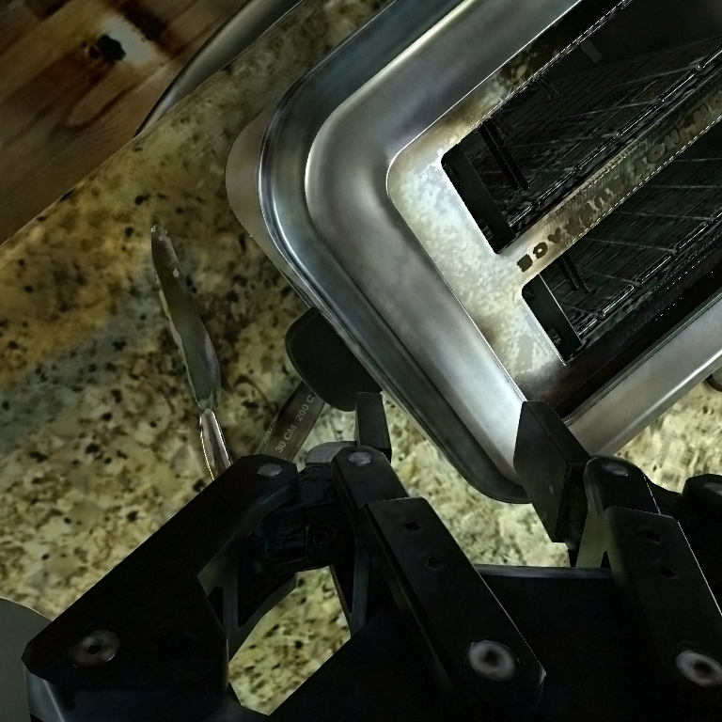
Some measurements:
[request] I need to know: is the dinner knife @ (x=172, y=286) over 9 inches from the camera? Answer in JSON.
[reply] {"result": true}
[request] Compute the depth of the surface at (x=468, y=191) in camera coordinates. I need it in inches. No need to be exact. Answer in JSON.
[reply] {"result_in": 8}
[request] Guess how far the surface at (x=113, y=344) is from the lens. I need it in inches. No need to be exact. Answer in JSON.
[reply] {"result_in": 14}
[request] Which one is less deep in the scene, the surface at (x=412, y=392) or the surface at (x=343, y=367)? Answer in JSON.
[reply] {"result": "surface at (x=412, y=392)"}
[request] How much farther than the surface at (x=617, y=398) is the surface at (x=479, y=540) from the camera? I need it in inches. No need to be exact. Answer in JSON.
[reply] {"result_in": 10}
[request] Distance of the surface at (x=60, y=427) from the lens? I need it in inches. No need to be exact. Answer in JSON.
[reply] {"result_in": 14}
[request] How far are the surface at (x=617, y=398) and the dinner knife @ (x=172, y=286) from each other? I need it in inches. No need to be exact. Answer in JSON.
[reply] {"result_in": 10}
